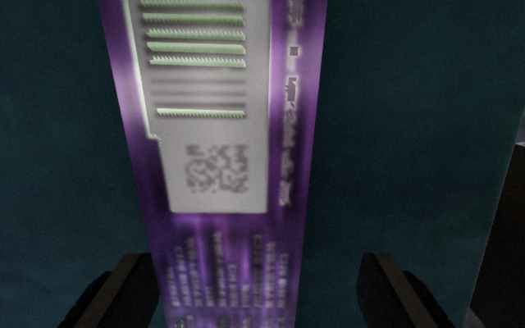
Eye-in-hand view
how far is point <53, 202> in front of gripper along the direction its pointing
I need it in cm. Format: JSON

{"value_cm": 3.9}

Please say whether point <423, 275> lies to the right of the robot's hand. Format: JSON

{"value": true}

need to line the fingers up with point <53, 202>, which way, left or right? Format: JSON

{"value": "left"}

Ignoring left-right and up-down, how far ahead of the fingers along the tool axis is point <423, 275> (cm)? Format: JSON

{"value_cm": 3.7}

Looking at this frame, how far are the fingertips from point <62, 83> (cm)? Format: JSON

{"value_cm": 10.2}

